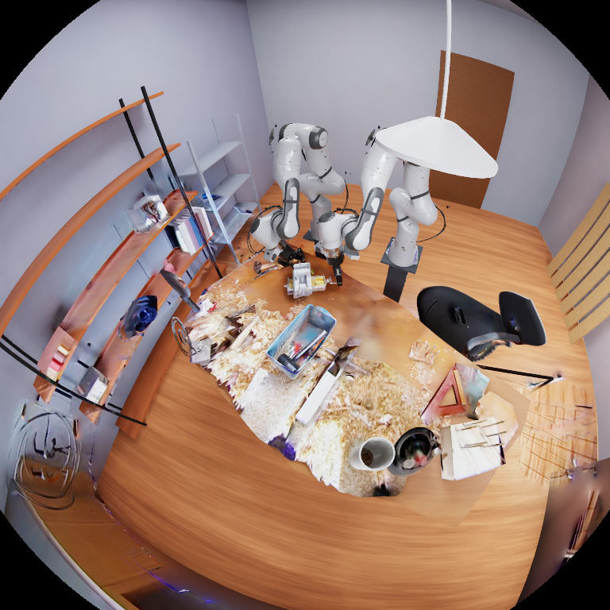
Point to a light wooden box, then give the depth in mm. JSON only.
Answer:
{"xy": [476, 455], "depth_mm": 610}

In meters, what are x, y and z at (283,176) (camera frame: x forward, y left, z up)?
(0.891, 0.084, 0.496)

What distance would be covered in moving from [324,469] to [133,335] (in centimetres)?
141.5

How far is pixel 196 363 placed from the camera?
104.1 centimetres

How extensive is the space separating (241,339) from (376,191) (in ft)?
2.590

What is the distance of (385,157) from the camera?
0.727 metres

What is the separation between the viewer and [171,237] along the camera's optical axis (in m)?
1.765

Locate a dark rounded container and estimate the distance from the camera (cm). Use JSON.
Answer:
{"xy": [415, 456], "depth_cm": 62.1}

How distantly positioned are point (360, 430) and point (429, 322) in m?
0.814

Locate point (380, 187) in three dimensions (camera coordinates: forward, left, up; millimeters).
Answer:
(788, -264, 410)

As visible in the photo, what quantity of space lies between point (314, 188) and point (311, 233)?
321 millimetres

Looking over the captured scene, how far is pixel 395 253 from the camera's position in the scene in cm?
124.0

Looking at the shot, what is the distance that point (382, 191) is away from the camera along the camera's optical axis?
789 millimetres

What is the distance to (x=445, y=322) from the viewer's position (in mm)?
1294

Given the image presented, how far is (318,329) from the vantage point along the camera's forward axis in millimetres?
1084

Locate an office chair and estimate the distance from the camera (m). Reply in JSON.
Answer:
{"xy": [473, 340], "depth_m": 1.021}

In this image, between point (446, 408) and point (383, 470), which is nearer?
point (383, 470)

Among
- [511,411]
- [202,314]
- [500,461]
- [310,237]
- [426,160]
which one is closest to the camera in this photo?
[426,160]

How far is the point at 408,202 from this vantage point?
0.991 m

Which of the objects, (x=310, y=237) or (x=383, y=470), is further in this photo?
(x=310, y=237)
